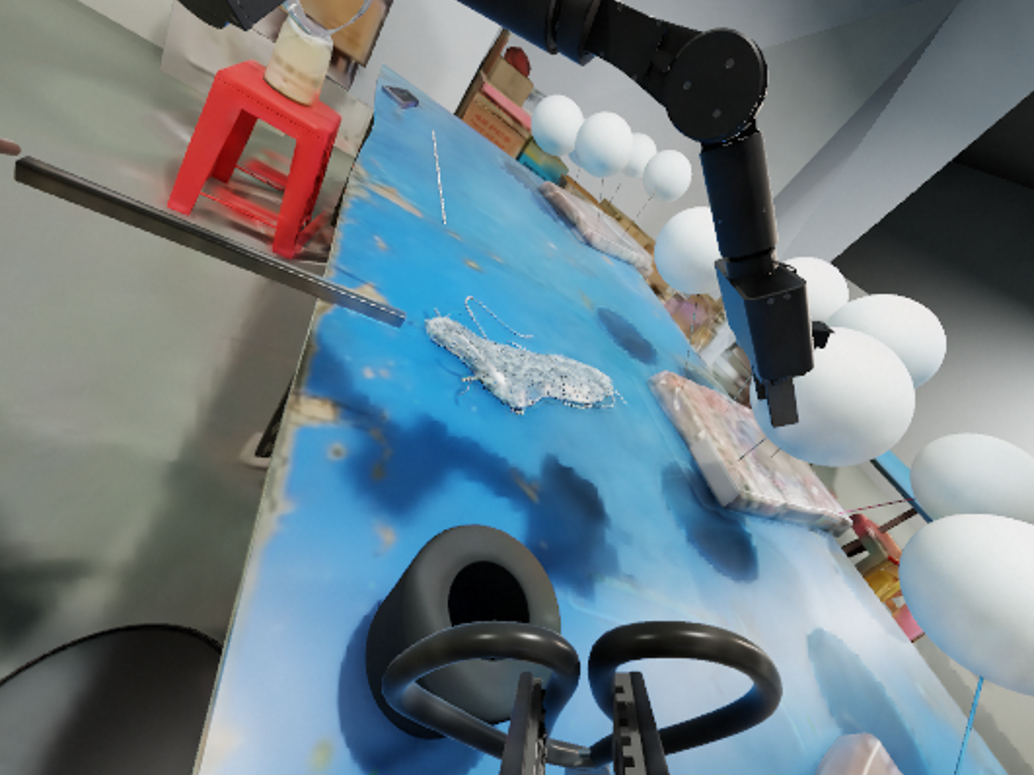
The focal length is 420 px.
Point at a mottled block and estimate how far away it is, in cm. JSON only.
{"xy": [785, 493], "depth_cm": 88.6}
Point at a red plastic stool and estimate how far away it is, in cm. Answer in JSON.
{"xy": [236, 86], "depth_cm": 123.8}
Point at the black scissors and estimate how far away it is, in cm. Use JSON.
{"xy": [419, 703], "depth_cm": 10.8}
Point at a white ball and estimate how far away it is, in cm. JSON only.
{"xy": [1013, 624], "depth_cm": 43.9}
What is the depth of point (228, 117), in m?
1.28
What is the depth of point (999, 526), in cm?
49.6
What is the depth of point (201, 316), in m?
1.17
